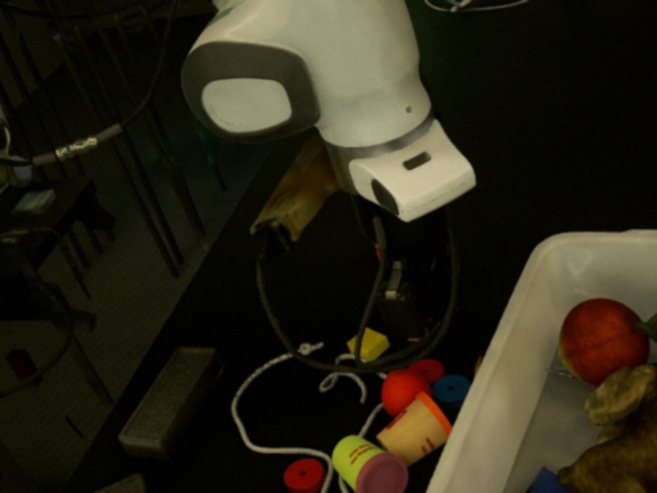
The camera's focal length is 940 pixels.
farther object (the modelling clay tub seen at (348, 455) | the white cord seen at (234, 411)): white cord
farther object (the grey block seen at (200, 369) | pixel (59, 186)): pixel (59, 186)
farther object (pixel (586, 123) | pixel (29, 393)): pixel (29, 393)
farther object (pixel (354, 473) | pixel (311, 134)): pixel (311, 134)
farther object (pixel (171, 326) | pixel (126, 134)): pixel (126, 134)
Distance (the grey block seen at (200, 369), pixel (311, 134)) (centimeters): 50.0
